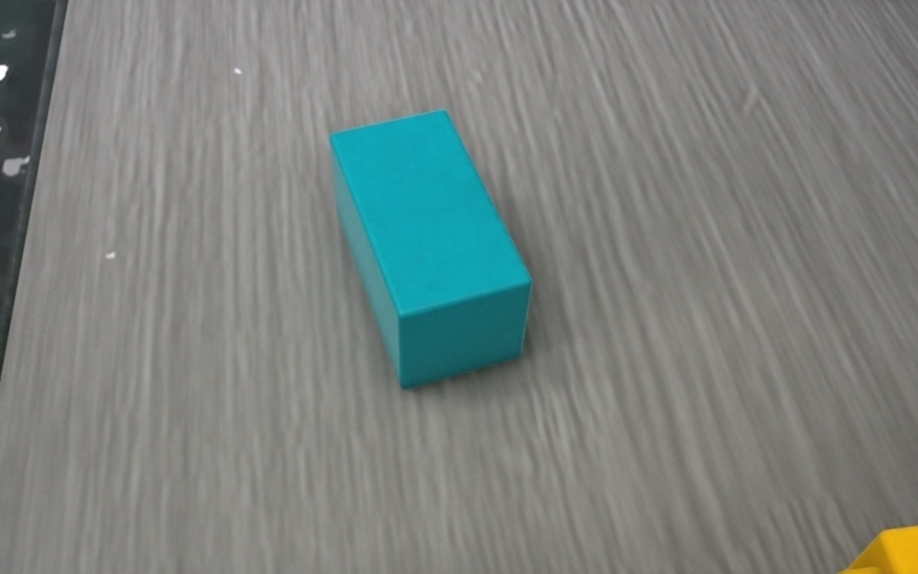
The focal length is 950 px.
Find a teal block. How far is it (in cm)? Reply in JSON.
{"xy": [470, 279], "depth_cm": 17.6}
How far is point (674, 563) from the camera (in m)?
0.171
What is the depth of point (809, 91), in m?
0.251
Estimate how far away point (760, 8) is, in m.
0.273
